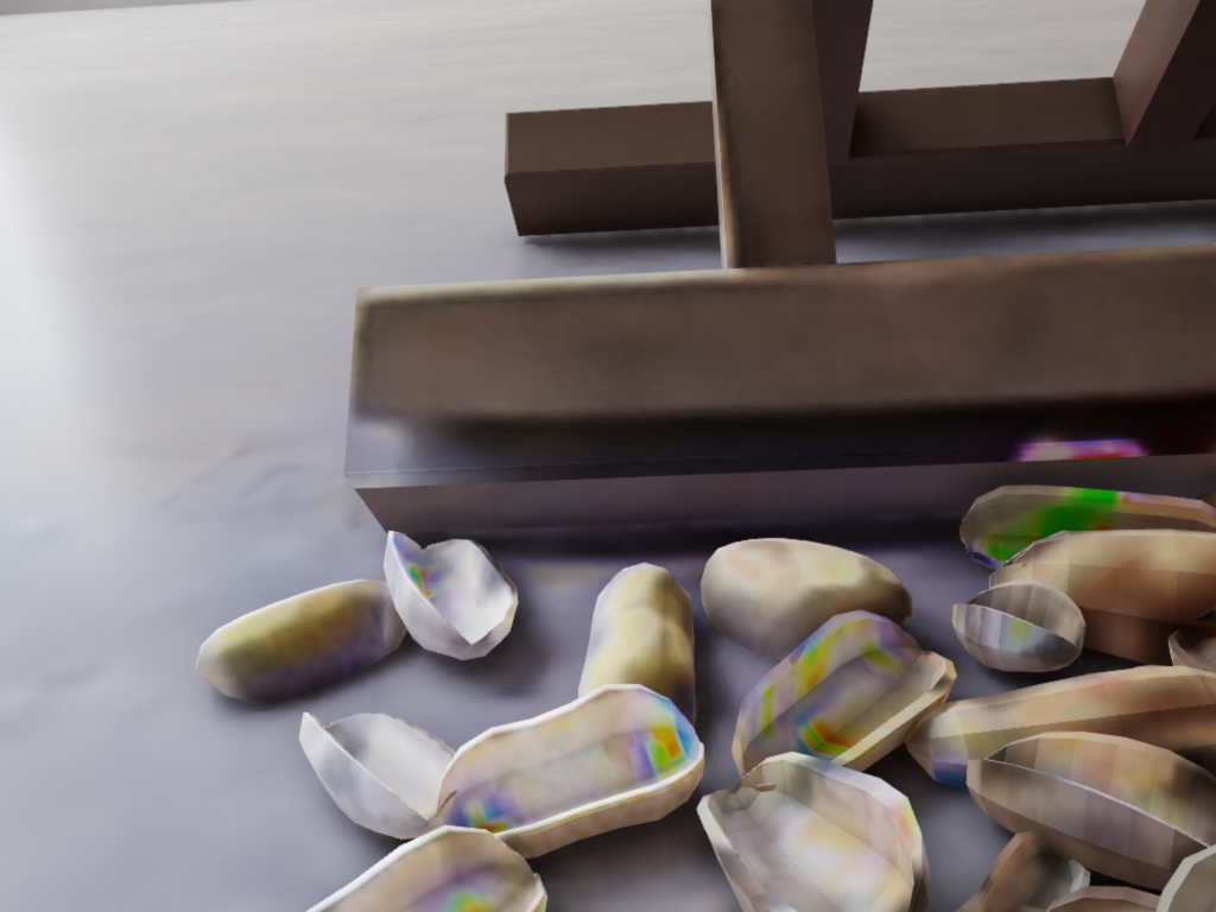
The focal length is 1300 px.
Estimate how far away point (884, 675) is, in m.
0.17
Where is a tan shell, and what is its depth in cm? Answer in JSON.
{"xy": [303, 626], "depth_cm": 18.7}
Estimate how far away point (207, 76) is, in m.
1.08
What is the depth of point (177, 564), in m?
0.23
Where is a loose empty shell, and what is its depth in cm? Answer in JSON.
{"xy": [498, 777], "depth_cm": 15.5}
